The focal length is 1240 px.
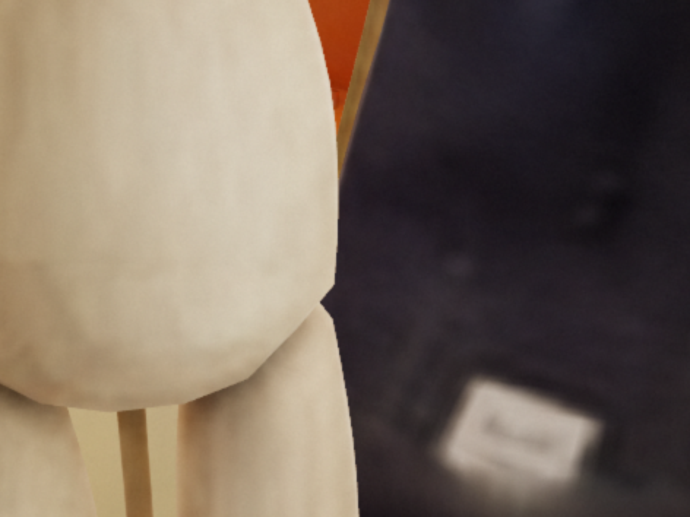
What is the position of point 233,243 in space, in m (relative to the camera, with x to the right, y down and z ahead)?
(-0.009, -0.001, 0.095)

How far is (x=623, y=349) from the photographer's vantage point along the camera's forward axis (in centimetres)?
67.6

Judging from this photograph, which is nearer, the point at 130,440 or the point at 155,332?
the point at 155,332

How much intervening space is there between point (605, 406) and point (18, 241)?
612mm

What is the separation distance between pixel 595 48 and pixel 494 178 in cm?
9.6

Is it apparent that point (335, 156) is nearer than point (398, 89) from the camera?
Yes

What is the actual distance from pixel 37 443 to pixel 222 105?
0.04m

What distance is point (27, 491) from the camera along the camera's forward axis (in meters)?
0.11

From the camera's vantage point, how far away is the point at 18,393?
0.11 meters

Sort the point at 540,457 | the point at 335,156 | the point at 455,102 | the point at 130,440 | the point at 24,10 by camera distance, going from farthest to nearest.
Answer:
the point at 455,102 > the point at 540,457 > the point at 130,440 > the point at 335,156 > the point at 24,10

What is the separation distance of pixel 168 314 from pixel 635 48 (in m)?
0.66

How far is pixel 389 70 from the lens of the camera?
2.406ft

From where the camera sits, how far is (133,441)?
0.13 meters

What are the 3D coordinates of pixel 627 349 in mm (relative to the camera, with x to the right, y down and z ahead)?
(151, 49, 676)

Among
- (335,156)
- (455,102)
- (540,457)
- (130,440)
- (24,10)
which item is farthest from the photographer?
(455,102)

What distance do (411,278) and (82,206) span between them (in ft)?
2.05

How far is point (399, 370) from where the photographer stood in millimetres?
707

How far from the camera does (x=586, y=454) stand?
676mm

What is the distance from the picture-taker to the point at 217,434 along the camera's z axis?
11.1 cm

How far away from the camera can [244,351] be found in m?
0.10

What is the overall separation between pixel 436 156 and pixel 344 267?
0.09 m

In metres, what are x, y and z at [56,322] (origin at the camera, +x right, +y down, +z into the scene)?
(-0.023, 0.005, 0.095)

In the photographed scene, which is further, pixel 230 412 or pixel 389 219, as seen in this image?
pixel 389 219
